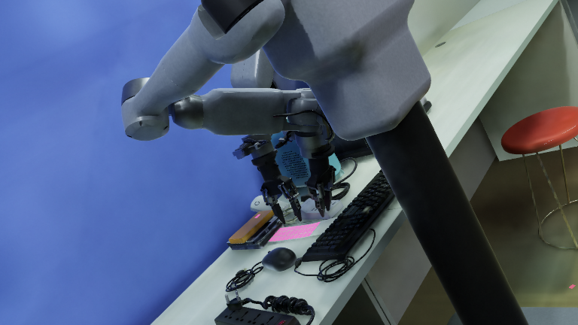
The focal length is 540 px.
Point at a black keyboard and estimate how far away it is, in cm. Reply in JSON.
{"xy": [366, 212], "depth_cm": 126.2}
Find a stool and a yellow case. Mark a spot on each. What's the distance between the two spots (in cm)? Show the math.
Stool: pixel (530, 132), depth ≈ 202.1 cm
Yellow case: pixel (248, 227), depth ≈ 151.1 cm
Difference across the image ≈ 106.9 cm
Depth difference = 202.1 - 151.1 = 51.0 cm
Straight-line distance = sqrt(difference across the image^2 + depth difference^2) = sqrt(106.9^2 + 51.0^2) = 118.4 cm
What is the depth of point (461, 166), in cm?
272.0
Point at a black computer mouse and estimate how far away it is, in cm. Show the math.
Pixel: (271, 261)
Edges: (279, 247), (279, 271)
Size in the image = 271 - 247 = 24 px
Real size ≈ 6.0 cm
Depth = focal length * real size / size in the image = 540 * 6.0 / 24 = 135.0 cm
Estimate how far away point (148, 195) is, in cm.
146.1
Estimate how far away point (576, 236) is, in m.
2.049
